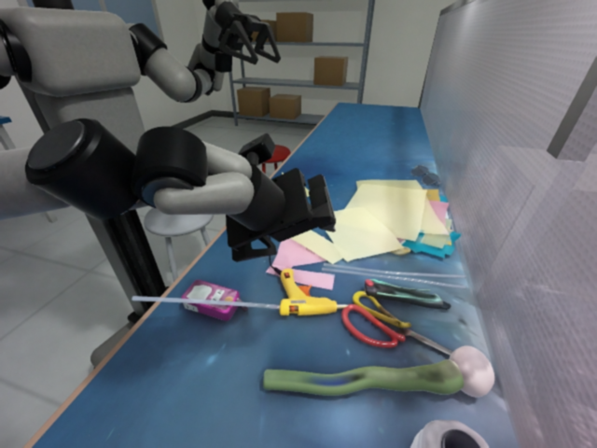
Operator: From where this photo was taken, how far away is the point at column 423, row 301?
Robot: The camera is 52.6 centimetres from the point at column 423, row 301.
Operator: camera to the pink paper strip at column 314, row 281 distance pls
Robot: It's roughly 58.6 centimetres from the lens.
Operator: For the pale yellow sheet at column 396, row 217 and the glue stick at column 195, row 301, which is farther from the camera?
Robot: The pale yellow sheet is the more distant one.
Operator: Does the point at column 67, row 134 or the point at column 239, row 256 sit farther from the camera?
Robot: The point at column 239, row 256 is farther.
Operator: Estimate depth: the white ball at column 472, row 369.
Robot: Somewhere near 37.9 centimetres.
Operator: Find the difference in distance from the camera, the point at column 101, row 352 versus the yellow hot glue gun at column 286, row 276.
Robot: That's about 48.3 centimetres.
Operator: At what distance from the camera does the point at column 109, row 109 appear?
Robot: The depth is 60.5 centimetres.
